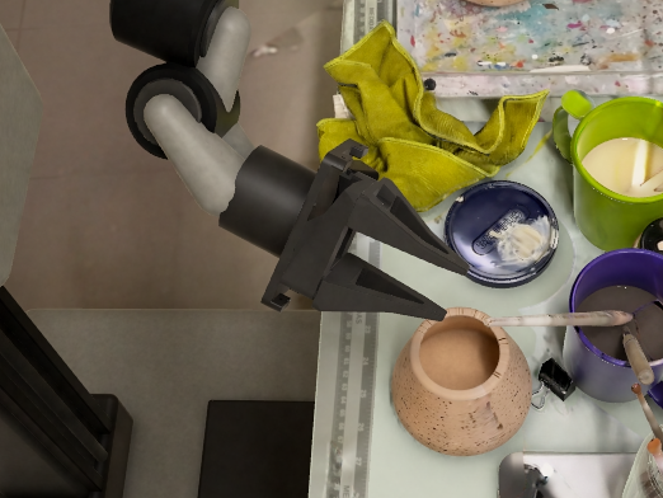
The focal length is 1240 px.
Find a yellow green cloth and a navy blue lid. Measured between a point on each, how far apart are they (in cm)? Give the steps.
Yellow green cloth: pixel (380, 111), depth ≈ 97.4 cm
Navy blue lid: pixel (493, 226), depth ≈ 95.0 cm
Difference in the image plane ≈ 12.5 cm
Depth difference = 97.4 − 95.0 = 2.4 cm
Distance = √(difference in the image plane² + depth difference²) = √(12.5² + 2.4²) = 12.7 cm
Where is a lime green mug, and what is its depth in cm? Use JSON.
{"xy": [615, 161], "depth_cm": 93.0}
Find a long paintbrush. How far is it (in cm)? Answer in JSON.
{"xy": [578, 318], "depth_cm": 79.9}
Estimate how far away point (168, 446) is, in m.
1.52
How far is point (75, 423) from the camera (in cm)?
132.0
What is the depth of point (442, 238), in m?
0.96
